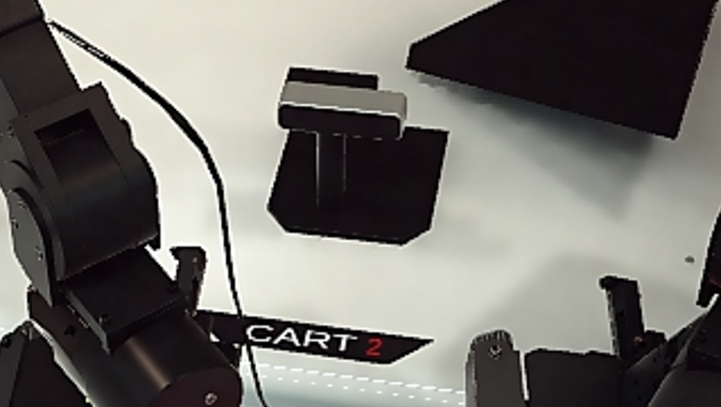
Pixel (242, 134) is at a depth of 1.33 metres.
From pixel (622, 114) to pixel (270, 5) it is 0.31 metres.
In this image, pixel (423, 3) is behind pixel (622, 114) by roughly 0.20 metres.
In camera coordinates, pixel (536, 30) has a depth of 1.39 metres.
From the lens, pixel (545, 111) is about 1.36 metres away.
